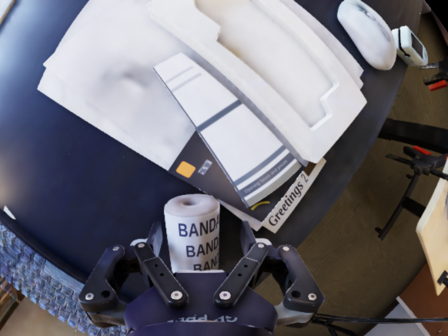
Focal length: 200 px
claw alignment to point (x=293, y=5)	4 in right; 9 in up
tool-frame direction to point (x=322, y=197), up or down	up
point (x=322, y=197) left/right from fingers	5 in right
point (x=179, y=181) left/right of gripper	left
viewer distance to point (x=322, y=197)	8 in
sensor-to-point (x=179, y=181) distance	7 in
